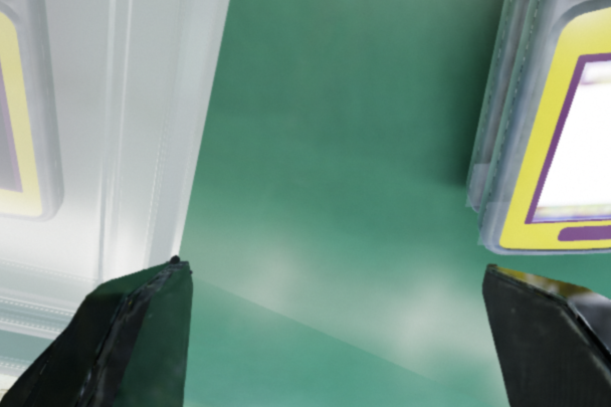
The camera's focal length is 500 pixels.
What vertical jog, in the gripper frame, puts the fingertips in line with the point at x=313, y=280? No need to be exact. down: 4 centimetres
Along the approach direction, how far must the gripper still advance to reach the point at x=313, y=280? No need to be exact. 5 centimetres
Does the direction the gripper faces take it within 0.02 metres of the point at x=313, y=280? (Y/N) N
